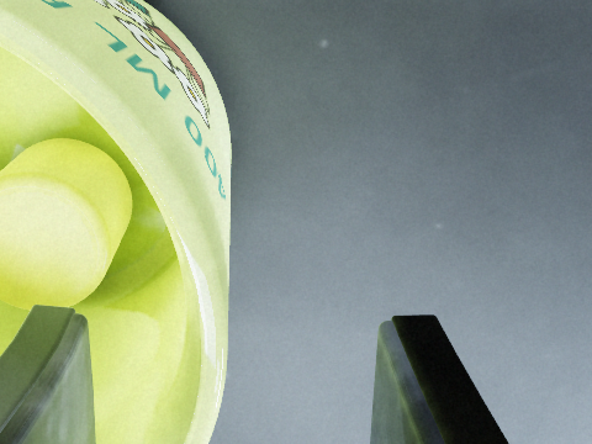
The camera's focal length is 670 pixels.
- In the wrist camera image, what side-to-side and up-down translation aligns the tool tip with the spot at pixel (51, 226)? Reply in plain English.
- 3.7 centimeters left and 0.6 centimeters up to line up with the spot at pixel (51, 226).
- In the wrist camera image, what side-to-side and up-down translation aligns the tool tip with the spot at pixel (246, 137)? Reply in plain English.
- 0.1 centimeters right and 1.6 centimeters up to line up with the spot at pixel (246, 137).
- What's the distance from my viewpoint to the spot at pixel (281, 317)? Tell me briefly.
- Around 18.3 centimeters.
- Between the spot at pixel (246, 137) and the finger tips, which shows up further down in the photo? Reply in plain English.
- The finger tips are further down in the photo.
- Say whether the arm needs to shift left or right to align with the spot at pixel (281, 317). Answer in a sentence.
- I'm going with right.
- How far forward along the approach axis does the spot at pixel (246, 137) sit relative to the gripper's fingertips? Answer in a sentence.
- It's 8.7 centimeters.
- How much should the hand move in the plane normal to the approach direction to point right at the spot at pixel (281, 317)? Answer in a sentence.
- The alignment correction needed for the spot at pixel (281, 317) in the gripper's frame is 1.1 centimeters right and 3.4 centimeters down.
